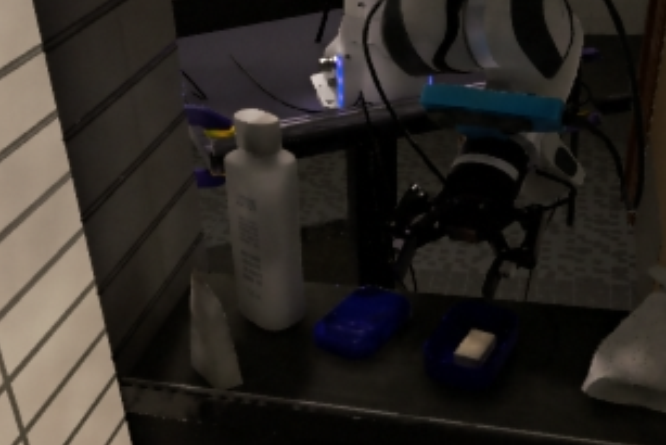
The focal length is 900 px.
**Question:** Wider than 3 cm? I mean the white bottle at column 259, row 198. Answer yes or no.
**Answer:** yes

**Question:** Give me the longest visible dimension of the white bottle at column 259, row 198. Report lengths in centimetres. Digits only.
**Answer:** 22.6

**Question:** How far back from the lens is the blue soap box lid at column 367, row 331 (centimetres)? Digits only.
**Answer:** 89.1

